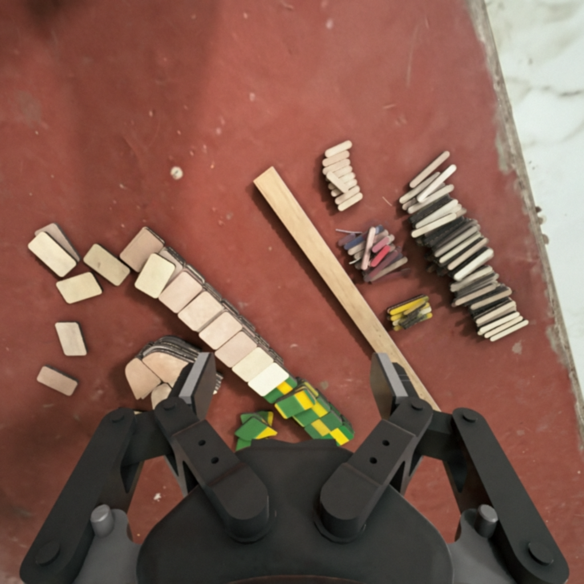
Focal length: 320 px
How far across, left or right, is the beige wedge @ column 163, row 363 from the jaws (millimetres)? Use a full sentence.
The off-center distance of the beige wedge @ column 163, row 363 from the gripper centerline is 151 millimetres left.
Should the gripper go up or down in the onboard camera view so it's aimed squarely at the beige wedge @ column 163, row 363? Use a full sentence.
Going by the hand-eye camera, the hand must shift toward the beige wedge @ column 163, row 363 down.
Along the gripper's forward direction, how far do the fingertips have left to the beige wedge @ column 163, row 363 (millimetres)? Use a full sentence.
The beige wedge @ column 163, row 363 lies ahead of the gripper tips, along the gripper axis, by 165 millimetres.
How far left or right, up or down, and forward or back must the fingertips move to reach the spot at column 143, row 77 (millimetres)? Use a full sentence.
To bring the fingertips to the spot at column 143, row 77, the gripper must move 144 millimetres left, 178 millimetres up and 212 millimetres forward.
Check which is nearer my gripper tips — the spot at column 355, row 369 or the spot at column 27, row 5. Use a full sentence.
Of the spot at column 27, row 5 and the spot at column 355, row 369, the fingertips are closer to the spot at column 355, row 369.
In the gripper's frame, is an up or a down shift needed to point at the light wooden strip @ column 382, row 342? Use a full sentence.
For pointing at the light wooden strip @ column 382, row 342, the required vertical shift in the tool frame is down.
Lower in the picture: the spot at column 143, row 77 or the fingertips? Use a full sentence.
The fingertips are lower in the picture.
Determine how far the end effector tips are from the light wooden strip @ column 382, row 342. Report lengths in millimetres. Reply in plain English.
Distance from the fingertips to the light wooden strip @ column 382, row 342: 254 millimetres.
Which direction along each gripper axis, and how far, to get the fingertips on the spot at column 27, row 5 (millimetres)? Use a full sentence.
In the gripper's frame, the offset from the fingertips to the spot at column 27, row 5 is 239 millimetres left, 234 millimetres up and 212 millimetres forward.
